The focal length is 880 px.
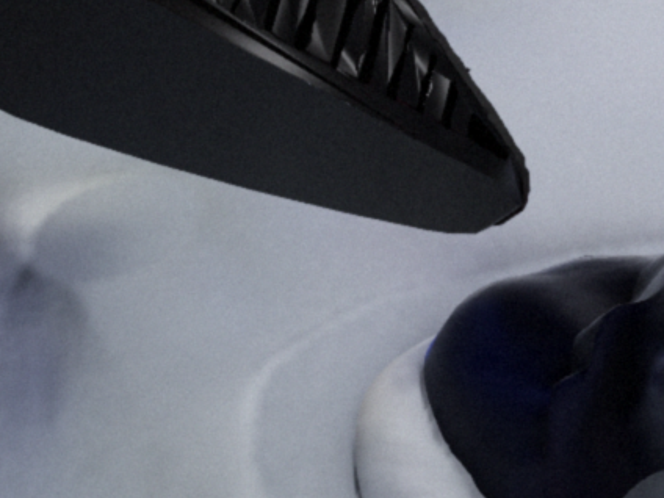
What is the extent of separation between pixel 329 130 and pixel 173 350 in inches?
5.13

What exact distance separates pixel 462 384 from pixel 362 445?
0.081 feet

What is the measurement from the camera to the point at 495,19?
29.7 cm

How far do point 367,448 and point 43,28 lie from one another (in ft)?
0.350

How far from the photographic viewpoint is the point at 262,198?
9.41 inches

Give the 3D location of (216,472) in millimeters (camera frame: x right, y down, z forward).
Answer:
(-22, 42, 169)

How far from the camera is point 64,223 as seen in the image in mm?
247

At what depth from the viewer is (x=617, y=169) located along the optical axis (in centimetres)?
21.9

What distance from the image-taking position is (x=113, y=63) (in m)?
0.074

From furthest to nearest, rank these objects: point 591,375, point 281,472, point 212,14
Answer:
point 281,472 → point 591,375 → point 212,14

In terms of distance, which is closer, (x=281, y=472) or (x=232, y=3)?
(x=232, y=3)

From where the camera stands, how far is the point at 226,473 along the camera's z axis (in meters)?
0.169

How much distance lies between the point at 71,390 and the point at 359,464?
70 mm

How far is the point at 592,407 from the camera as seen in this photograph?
12.6cm

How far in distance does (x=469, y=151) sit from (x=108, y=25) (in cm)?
3.2

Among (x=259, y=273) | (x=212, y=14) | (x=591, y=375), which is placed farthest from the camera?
(x=259, y=273)

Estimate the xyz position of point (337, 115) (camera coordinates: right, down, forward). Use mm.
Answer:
(1, -11, 75)

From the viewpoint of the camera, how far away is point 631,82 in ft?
0.822

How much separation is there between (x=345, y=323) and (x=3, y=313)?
8.5cm

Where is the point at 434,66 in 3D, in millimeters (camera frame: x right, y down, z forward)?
(9, -17, 80)

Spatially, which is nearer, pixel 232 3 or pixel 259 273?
pixel 232 3

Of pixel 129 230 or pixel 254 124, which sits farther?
pixel 129 230

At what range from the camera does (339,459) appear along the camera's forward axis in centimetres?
16.6
